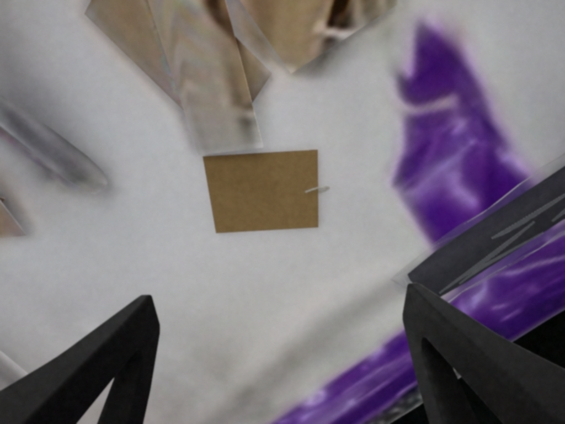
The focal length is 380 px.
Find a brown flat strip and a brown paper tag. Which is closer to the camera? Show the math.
Brown flat strip: pixel (201, 44), depth ≈ 13.8 cm
Brown paper tag: pixel (236, 206), depth ≈ 17.8 cm
Compare the depths: 13.8 < 17.8
Closer to the camera: brown flat strip
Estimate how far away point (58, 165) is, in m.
0.15
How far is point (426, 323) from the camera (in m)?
0.09
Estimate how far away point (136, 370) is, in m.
0.10
